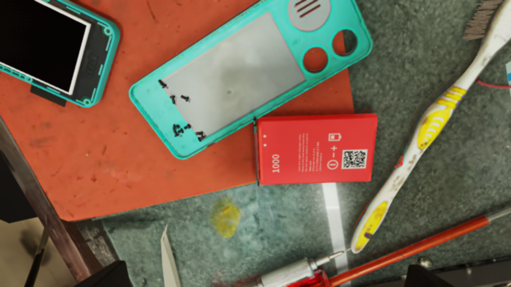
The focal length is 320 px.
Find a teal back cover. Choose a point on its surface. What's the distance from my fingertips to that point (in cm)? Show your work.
Where the fingertips would meet: pixel (265, 277), depth ≈ 10.6 cm
Teal back cover: pixel (252, 79), depth ≈ 17.3 cm
Ahead = object depth - fingertip depth = 17.3 - 10.6 = 6.7 cm
Right of the fingertips ≈ -0.5 cm
Down from the fingertips ≈ -7.9 cm
Straight-line distance = √(ahead² + right² + down²) = √(6.7² + (-0.5)² + (-7.9)²) = 10.4 cm
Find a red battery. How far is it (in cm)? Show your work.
Pixel: (328, 139)
Edges: (259, 151), (374, 147)
Apparent span = √((374 - 259)² + (151 - 147)²) = 115 px
Actual span ≈ 6.6 cm
Depth = focal length × actual span / apparent span = 320 × 6.6 / 115 = 18.4 cm
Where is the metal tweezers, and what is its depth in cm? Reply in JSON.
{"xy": [169, 268], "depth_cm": 22.2}
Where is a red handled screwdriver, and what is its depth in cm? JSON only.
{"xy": [377, 263], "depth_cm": 21.6}
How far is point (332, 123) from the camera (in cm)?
17.8
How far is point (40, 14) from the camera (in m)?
0.157
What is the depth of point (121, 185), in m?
0.204
